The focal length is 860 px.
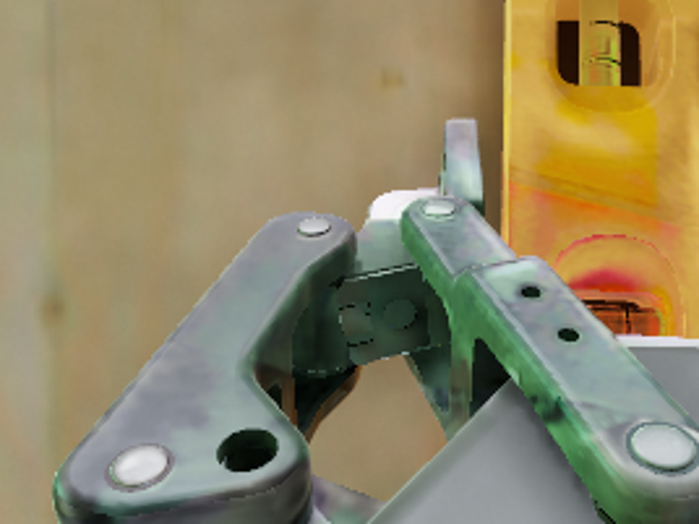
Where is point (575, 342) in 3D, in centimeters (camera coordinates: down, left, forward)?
(0.9, -2.5, 9.2)

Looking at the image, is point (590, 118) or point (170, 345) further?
point (590, 118)

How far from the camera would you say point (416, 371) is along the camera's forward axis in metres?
0.134

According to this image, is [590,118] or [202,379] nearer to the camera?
[202,379]

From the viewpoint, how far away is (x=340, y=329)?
0.422 feet

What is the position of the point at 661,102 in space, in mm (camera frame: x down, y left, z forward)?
(-32, -62, 163)

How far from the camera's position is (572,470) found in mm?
87

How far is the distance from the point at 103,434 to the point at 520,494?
42mm

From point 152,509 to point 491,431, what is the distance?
0.112ft

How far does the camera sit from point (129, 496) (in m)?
0.084

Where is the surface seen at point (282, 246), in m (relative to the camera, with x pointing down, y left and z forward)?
(-0.003, 0.009, 0.122)

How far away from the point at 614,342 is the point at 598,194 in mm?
76

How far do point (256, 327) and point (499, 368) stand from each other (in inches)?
1.21

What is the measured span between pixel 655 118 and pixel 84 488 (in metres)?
0.125

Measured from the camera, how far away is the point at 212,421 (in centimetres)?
9.2

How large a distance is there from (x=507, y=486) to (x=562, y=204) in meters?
0.087

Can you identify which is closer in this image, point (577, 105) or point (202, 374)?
point (202, 374)

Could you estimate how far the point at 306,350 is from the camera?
13.0 centimetres

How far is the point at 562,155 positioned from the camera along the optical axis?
164 millimetres

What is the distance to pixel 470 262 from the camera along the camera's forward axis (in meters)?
0.115

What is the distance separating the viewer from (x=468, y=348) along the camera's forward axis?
0.108 m
